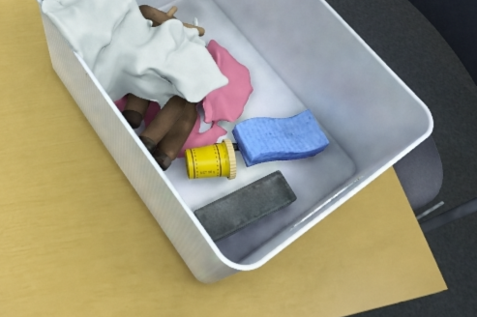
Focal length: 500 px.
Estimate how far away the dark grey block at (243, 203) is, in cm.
56.6
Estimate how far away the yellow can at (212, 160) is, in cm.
64.8
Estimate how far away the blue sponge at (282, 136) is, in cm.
66.9
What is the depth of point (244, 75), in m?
0.698
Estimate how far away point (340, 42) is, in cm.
60.4
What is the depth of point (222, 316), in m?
0.567
